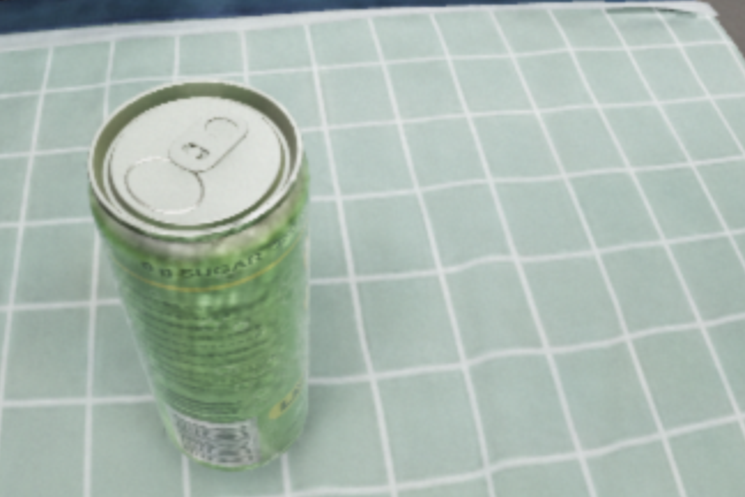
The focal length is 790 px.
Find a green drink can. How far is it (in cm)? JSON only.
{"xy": [178, 173], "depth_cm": 18.8}
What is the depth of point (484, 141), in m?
0.40
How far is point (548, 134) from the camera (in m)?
0.40
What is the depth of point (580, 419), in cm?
28.8
